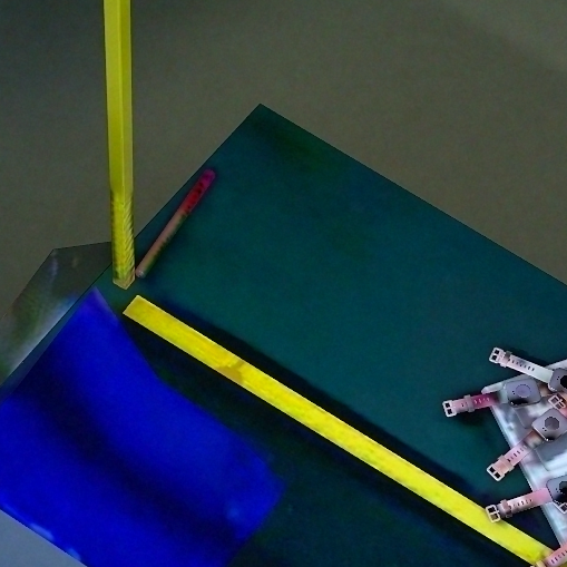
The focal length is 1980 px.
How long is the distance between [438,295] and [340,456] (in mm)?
277

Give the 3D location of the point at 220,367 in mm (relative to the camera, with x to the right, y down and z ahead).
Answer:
(-82, 108, 2559)

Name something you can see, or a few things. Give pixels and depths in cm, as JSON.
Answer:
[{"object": "small rod", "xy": [148, 264], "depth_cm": 262.0}]

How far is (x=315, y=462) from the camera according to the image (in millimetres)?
2493

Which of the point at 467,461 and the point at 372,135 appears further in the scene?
the point at 372,135

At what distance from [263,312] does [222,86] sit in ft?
3.683

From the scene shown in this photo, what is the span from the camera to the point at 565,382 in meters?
2.541

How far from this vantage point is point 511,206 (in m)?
3.540

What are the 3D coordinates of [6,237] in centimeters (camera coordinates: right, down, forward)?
(-48.3, -8.0, 345.2)

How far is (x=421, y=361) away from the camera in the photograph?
2.579 meters

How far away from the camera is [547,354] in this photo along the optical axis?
2.593m

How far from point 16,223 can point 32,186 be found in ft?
0.271

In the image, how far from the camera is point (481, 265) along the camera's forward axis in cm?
266.3

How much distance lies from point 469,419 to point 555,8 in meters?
1.463

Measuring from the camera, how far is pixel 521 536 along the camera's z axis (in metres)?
2.452

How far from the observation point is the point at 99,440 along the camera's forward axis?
8.183ft

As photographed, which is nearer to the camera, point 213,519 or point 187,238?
point 213,519

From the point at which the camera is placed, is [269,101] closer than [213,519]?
No
